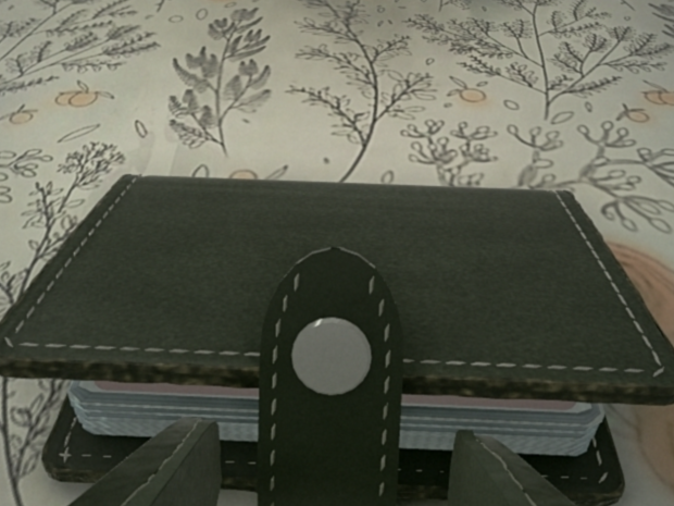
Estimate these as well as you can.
- lens-to-spot at <317, 397> distance: 8.8 cm
- sensor-to-spot at <457, 467> distance: 9.3 cm
- extra depth of the spot at <328, 223> over the spot at <616, 400>: 3.9 cm
